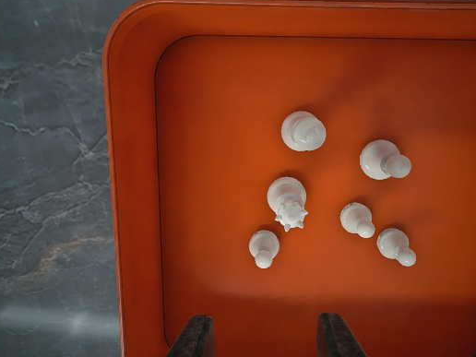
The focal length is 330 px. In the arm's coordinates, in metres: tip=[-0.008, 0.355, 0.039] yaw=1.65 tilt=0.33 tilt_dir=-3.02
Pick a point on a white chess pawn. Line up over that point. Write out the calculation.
White chess pawn: at (399, 248)
Going straight down, the gripper lands at: (266, 252)
Gap right in the picture ≈ 0.066 m
Gap up in the picture ≈ 0.001 m
Picture right, in the arm's axes = (cos(yaw), sin(yaw)) = (cos(1.65), sin(1.65)) = (-0.079, 0.997)
Picture up, in the arm's axes = (-sin(yaw), cos(yaw)) = (-0.997, -0.079)
Move = gap right × picture right + gap up × picture up = 0.066 × (-0.079, 0.997) + 0.001 × (-0.997, -0.079) = (-0.006, 0.066) m
Goal = tip + move = (-0.008, 0.355) + (-0.006, 0.066) = (-0.014, 0.421) m
Length of the move = √((-0.006)² + 0.066²) = 0.066 m
Lined up before the move (within 0.02 m)? 0.066 ≥ 0.02, so no
